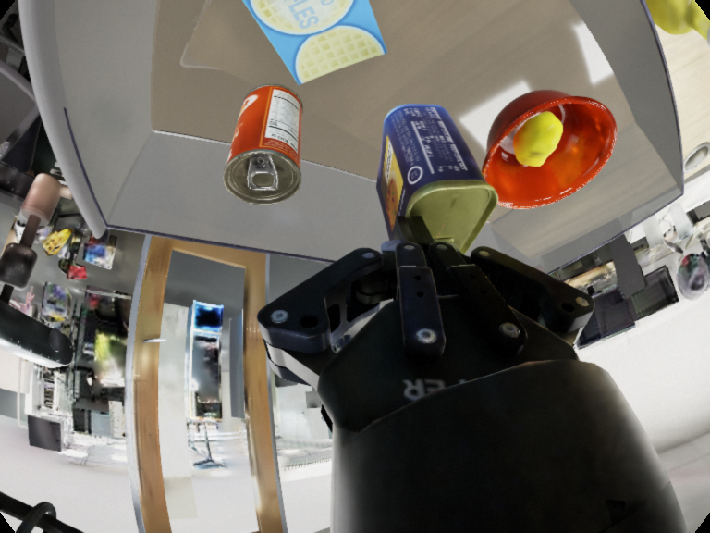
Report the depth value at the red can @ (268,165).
17.8 cm
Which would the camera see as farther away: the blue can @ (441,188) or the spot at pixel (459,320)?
the blue can @ (441,188)
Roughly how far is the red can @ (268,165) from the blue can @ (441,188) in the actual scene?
10.9 cm
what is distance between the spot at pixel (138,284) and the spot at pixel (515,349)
195.5 cm
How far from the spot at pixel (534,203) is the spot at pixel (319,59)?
27.3 cm
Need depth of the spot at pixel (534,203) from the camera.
29.6 cm
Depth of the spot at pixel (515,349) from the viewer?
7.2 cm
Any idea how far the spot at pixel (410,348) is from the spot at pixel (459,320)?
2.5 cm
